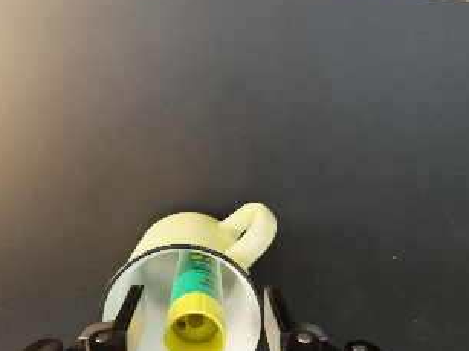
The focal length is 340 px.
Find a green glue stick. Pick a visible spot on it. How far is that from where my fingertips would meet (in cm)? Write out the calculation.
Where the fingertips would meet: pixel (204, 300), depth ≈ 17.7 cm
Green glue stick: pixel (203, 309), depth ≈ 16.1 cm
Forward = object depth - fingertip depth = 16.1 - 17.7 = -1.6 cm
Right of the fingertips ≈ 0.0 cm
Down from the fingertips ≈ -0.2 cm
Total distance = sqrt(forward^2 + right^2 + down^2) = sqrt((-1.6)^2 + 0.0^2 + (-0.2)^2) = 1.6 cm
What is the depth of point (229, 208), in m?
0.278
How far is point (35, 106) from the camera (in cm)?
26.8
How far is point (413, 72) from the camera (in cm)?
26.7
